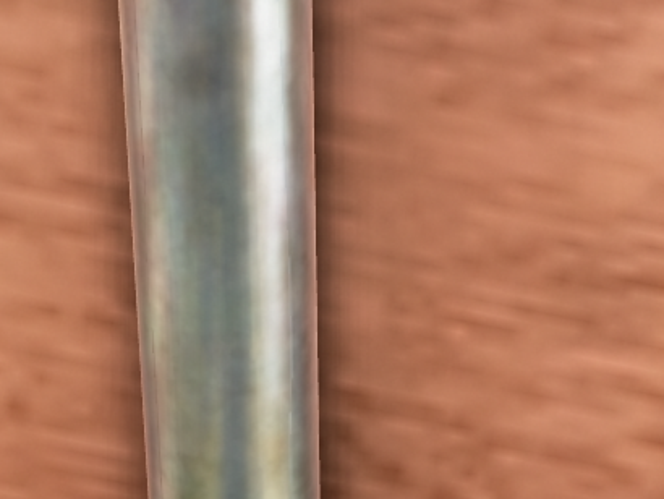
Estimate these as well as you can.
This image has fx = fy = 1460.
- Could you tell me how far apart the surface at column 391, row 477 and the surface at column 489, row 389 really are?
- 1 centimeter.
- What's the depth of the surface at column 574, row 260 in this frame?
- 10 centimeters.
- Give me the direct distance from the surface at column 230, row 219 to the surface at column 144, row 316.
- 1 centimeter.
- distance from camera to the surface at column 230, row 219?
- 9 centimeters.
